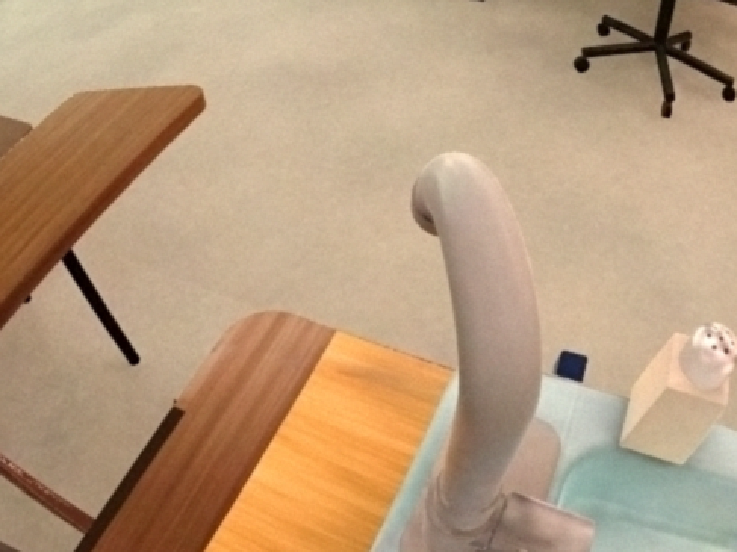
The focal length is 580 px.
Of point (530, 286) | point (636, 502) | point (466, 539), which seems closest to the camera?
point (530, 286)

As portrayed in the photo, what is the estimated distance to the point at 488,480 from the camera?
14.9cm

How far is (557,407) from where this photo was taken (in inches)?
10.59

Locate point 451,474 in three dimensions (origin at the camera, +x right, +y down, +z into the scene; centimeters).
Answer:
(2.4, 5.7, 15.7)

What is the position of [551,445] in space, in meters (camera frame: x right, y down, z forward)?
(0.084, 0.077, 0.246)

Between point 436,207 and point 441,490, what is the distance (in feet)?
0.312

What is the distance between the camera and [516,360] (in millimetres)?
117

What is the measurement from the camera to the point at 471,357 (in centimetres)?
12.1

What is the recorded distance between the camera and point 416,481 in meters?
0.250

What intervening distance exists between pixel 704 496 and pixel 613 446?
64mm

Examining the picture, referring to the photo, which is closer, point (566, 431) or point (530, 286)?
point (530, 286)

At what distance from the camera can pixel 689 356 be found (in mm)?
204

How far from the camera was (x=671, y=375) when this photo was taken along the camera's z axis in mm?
213

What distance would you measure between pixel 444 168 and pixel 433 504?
0.119 metres

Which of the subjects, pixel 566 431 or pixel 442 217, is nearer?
pixel 442 217

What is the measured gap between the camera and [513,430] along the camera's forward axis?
0.410 feet

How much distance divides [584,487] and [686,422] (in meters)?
0.081
